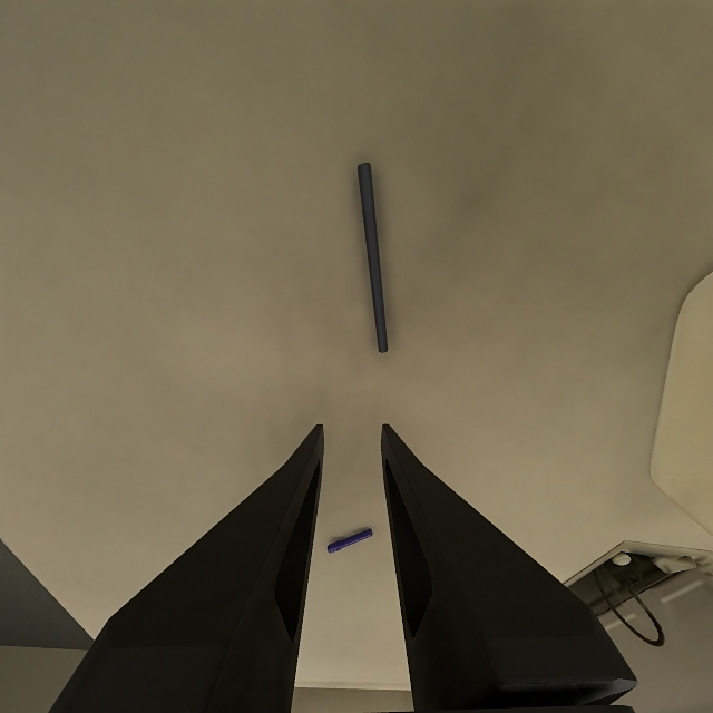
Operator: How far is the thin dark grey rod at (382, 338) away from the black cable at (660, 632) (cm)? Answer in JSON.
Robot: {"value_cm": 45.8}
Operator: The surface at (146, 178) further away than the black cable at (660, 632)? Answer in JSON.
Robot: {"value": false}
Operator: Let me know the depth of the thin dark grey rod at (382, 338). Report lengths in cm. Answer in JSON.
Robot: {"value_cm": 11.8}
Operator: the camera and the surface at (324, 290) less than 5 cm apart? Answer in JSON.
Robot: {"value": false}
